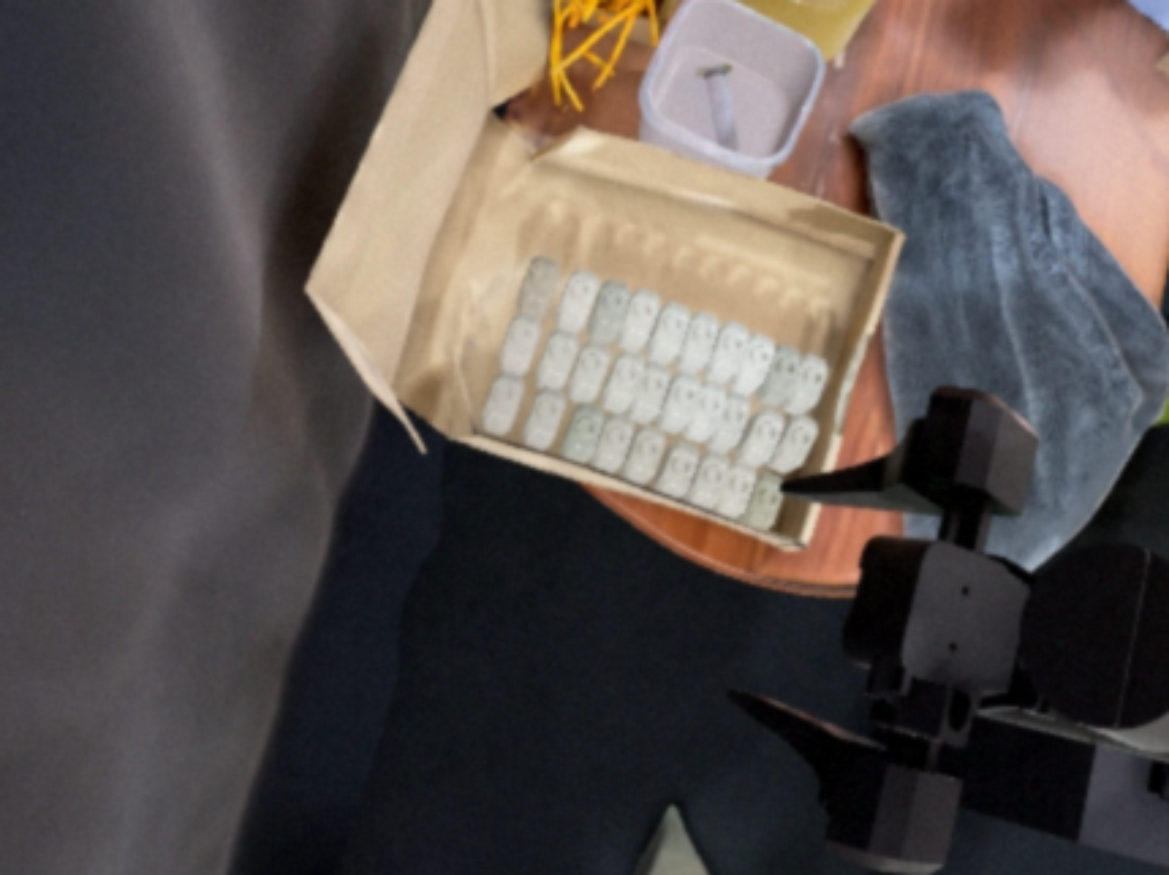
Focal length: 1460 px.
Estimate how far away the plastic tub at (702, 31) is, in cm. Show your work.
Real size ~ 10.1 cm
Edges: (652, 54), (804, 124)
Size in pixels = sqrt((804 - 652)**2 + (124 - 54)**2) = 167 px
Distance from the camera = focal length * real size / size in pixels = 1460 * 10.1 / 167 = 88.3 cm
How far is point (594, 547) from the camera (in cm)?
139.4
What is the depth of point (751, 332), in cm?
93.2
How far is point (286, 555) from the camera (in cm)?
101.8
